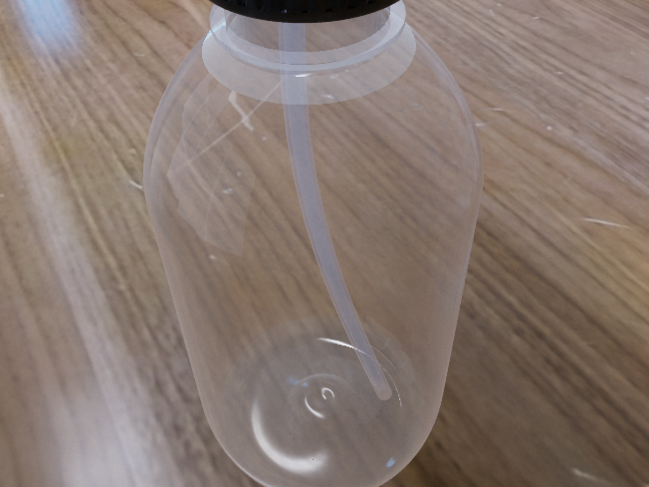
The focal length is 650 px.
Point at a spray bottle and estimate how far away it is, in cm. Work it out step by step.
Location: (292, 320)
Edges: (160, 254), (471, 248)
Span in the image = sqrt((471 - 160)^2 + (254 - 248)^2) = 311 px
Physical span: about 5.2 cm
Distance = focal length * physical span / span in the image = 650 * 5.2 / 311 = 10.9 cm
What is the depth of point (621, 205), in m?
0.239
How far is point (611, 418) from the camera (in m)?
0.180
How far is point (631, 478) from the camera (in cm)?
16.8
